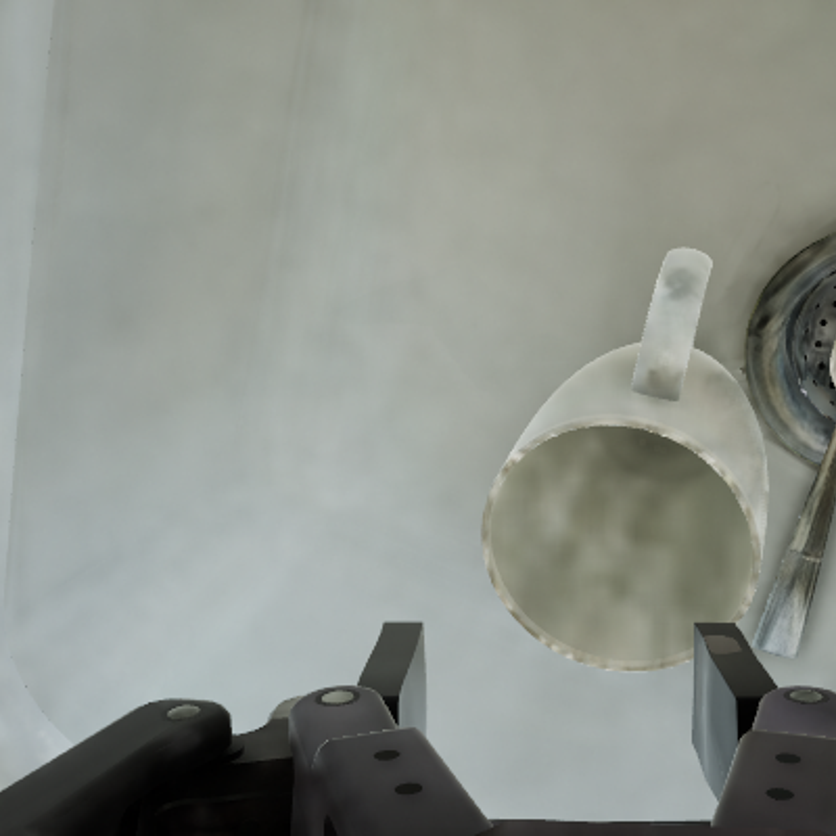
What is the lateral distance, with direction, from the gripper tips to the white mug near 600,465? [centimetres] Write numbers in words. right by three centimetres
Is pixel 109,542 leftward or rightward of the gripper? left
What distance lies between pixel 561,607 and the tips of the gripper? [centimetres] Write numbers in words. twenty-two centimetres
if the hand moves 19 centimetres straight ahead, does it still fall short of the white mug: yes
